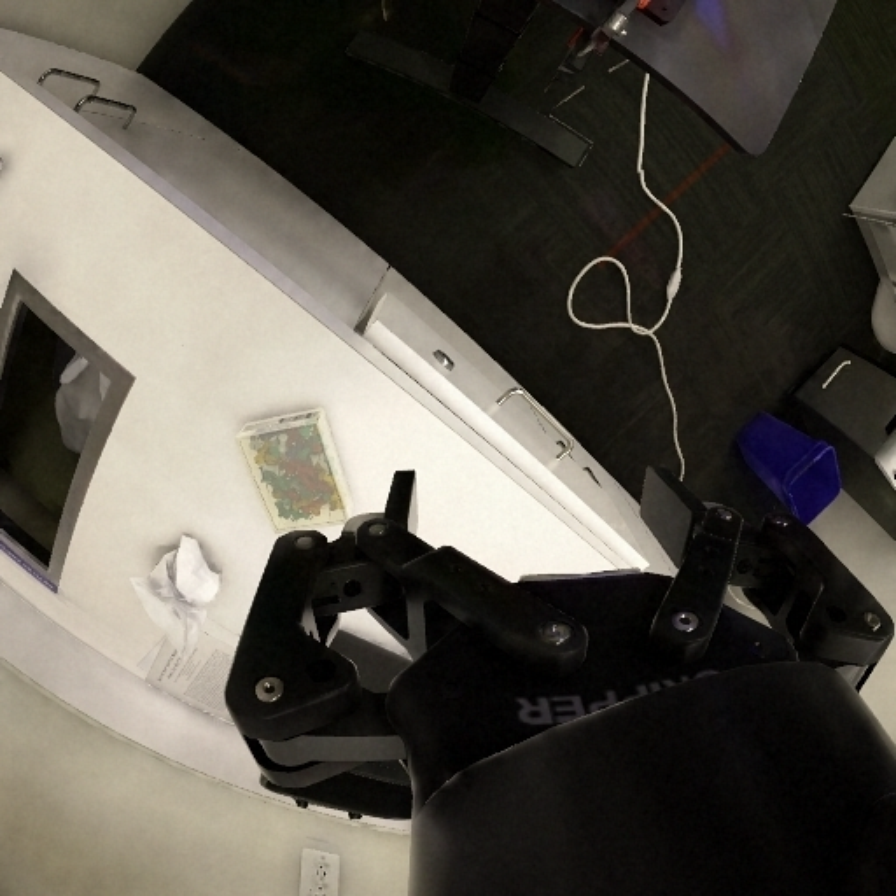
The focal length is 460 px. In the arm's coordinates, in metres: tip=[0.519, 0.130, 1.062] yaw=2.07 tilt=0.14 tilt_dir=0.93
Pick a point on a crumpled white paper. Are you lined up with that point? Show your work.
Crumpled white paper: at (170, 594)
Where the gripper would land: (432, 254)
Gap right in the image ≈ -0.287 m
Gap up in the image ≈ -0.193 m
Image right, in the arm's axes = (cos(yaw), sin(yaw)) = (cos(2.07), sin(2.07)) = (-0.479, 0.878)
Image up, in the arm's axes = (-sin(yaw), cos(yaw)) = (-0.878, -0.479)
Move = gap right · image right + gap up · image up = -0.287 · (-0.479, 0.878) + (-0.193) · (-0.878, -0.479) = (0.307, -0.160) m
Target = tip + move = (0.519, 0.130) + (0.307, -0.160) = (0.826, -0.030) m
Distance to move = √(0.307² + (-0.160)²) = 0.346 m
Lined up (within 0.02 m)? 0.346 ≥ 0.02, so no
